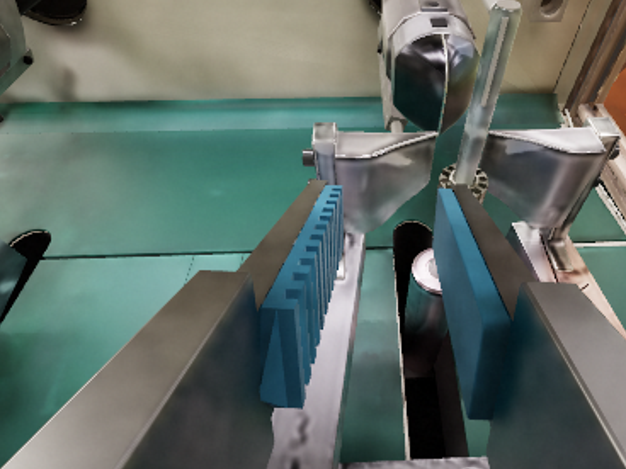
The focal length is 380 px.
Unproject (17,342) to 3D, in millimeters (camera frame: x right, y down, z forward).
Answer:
(-160, 62, 255)

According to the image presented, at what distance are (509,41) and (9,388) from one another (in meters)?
0.286

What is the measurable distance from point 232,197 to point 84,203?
0.359 ft

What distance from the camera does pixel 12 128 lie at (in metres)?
0.394

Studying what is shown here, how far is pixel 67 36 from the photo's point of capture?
34.5 centimetres

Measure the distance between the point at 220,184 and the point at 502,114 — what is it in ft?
0.842

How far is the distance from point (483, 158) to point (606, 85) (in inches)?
9.87

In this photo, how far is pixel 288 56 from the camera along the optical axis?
332 millimetres

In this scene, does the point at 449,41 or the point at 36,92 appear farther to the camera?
the point at 36,92

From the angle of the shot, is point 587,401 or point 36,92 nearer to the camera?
point 587,401

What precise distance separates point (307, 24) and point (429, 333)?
25.6 cm

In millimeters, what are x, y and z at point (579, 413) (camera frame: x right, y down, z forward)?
(19, 13, 24)

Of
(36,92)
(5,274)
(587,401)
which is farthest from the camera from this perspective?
(36,92)

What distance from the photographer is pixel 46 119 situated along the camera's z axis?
1.296ft

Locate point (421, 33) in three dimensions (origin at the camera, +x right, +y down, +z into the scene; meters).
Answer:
(0.053, -0.091, 0.164)

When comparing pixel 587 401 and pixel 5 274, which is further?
pixel 5 274

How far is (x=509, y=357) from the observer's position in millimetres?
39

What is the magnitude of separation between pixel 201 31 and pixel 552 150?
29.8cm

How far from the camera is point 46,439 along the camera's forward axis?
0.085 feet

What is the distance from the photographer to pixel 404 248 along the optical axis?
29.6 centimetres

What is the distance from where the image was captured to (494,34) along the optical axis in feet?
0.288

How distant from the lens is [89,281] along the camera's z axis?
10.84 inches

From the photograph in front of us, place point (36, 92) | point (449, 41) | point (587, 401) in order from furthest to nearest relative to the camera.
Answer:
point (36, 92)
point (449, 41)
point (587, 401)
